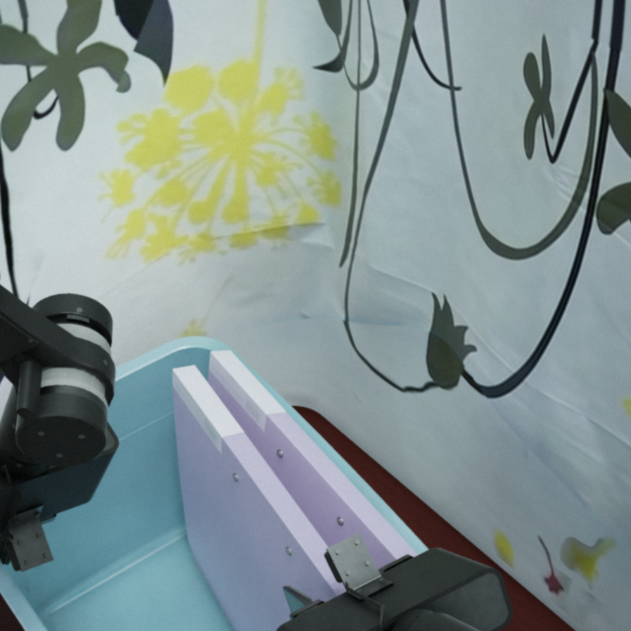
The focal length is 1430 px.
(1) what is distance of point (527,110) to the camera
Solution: Point (527,110) sits about 100.9cm away.
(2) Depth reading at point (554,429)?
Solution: Somewhere near 117.2cm.
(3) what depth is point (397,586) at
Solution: It's about 97.9cm away.
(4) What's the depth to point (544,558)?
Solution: I'd estimate 129.9cm.
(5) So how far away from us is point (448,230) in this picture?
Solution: Around 118.1cm.
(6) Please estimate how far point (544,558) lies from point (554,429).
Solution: Around 18.1cm, point to point.
